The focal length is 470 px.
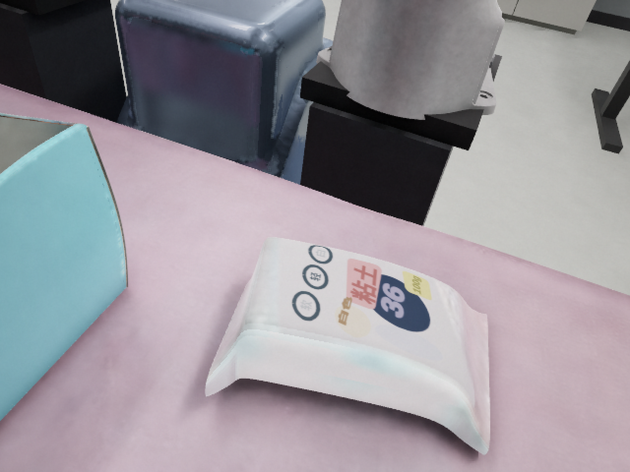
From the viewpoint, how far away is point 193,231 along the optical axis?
30.6 centimetres

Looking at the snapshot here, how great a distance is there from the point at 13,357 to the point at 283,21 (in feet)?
1.513

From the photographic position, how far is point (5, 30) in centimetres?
55.5

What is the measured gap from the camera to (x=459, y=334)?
23.1 cm

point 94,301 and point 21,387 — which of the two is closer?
point 21,387

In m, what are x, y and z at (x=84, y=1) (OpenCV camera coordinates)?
(-0.297, -0.303, 0.600)

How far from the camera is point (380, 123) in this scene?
1.456 ft

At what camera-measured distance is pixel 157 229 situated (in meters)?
0.303

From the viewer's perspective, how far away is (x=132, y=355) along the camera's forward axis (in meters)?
0.235

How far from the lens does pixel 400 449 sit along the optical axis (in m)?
0.216

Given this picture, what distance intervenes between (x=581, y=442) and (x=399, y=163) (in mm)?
285

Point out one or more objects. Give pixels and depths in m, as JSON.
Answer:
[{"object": "white pack", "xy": [333, 336], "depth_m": 0.203}]

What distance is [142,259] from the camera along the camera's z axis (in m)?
0.283

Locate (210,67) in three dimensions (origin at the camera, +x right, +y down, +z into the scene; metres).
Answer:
(-0.119, -0.192, 0.530)

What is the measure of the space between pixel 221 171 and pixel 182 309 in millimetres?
131

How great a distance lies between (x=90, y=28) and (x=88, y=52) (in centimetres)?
3.2

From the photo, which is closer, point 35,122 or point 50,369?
point 35,122

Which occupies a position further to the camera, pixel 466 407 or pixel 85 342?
pixel 85 342
